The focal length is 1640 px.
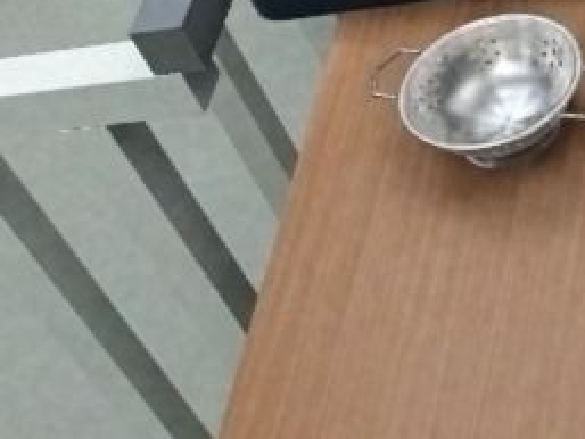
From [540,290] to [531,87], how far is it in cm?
13.1

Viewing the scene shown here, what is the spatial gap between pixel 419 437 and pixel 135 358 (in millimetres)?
687

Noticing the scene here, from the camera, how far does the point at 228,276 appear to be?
1.286 metres

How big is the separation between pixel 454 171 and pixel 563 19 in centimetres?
11.7

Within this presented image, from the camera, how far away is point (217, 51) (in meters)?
1.587

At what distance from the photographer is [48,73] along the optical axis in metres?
1.138

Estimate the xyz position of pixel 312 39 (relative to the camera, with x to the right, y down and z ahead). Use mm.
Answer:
(19, -169, 1535)

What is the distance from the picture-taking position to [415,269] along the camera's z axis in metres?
0.829

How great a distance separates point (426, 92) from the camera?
2.860 feet

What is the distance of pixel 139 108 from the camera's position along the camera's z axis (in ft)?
3.663

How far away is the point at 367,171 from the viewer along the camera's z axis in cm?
89.0

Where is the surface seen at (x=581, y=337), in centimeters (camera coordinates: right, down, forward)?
(13.4, 5.5, 76.0)

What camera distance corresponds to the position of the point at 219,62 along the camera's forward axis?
5.222 feet

